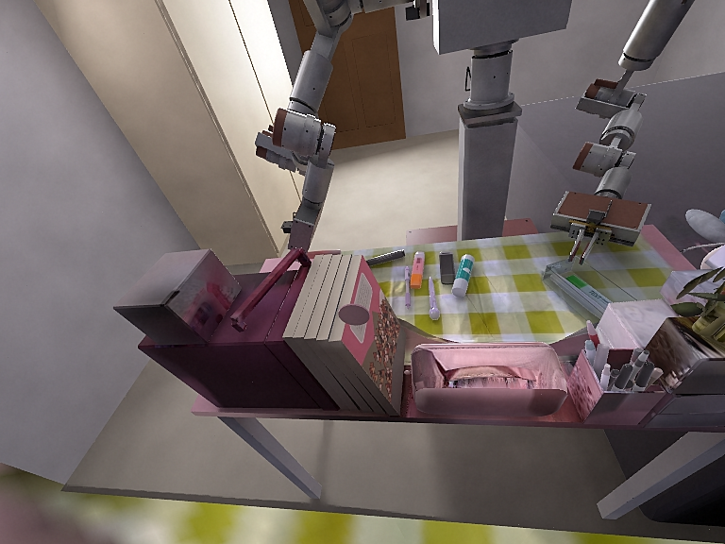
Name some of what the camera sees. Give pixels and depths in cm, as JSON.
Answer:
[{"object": "pink pen holder", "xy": [583, 373], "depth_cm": 43.2}, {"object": "dark maroon box", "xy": [262, 329], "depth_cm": 43.2}, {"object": "book", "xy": [328, 376], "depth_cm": 45.3}, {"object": "grey box", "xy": [199, 294], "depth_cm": 42.6}, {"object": "pink pencil case", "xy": [514, 364], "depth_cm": 43.8}, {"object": "text marker highlighter", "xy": [592, 291], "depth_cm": 59.7}]

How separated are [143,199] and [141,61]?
66.3cm

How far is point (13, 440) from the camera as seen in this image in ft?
3.60

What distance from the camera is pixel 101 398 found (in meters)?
1.40

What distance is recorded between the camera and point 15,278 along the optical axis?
1.14 m

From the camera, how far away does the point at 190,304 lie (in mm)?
410

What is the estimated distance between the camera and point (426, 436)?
112.1 centimetres

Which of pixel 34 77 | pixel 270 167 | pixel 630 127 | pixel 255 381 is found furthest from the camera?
pixel 270 167

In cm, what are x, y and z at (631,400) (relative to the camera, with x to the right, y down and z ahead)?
(34.3, 16.4, 39.3)

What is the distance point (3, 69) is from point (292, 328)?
65.66 inches

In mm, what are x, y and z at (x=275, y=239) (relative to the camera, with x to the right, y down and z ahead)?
(-574, -214, 2023)

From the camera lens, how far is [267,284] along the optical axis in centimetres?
44.0

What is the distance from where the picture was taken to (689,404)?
0.38 meters

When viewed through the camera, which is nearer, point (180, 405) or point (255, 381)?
point (255, 381)

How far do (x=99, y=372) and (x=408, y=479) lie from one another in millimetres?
1418

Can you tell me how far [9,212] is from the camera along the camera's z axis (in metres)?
1.13

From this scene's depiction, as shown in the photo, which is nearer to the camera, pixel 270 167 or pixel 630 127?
pixel 630 127

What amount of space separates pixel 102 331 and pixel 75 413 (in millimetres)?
346
